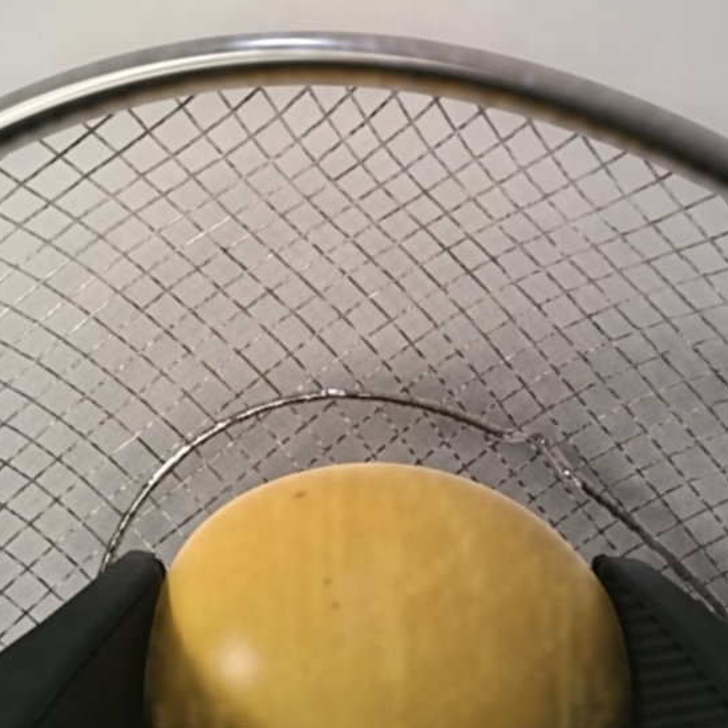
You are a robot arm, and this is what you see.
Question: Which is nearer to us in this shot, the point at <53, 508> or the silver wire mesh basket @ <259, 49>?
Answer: the silver wire mesh basket @ <259, 49>

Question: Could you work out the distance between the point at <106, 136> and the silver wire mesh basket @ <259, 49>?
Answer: 7.9 centimetres

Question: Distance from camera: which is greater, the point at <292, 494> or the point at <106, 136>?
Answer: the point at <106, 136>

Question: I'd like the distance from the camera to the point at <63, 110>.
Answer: 9.8 centimetres

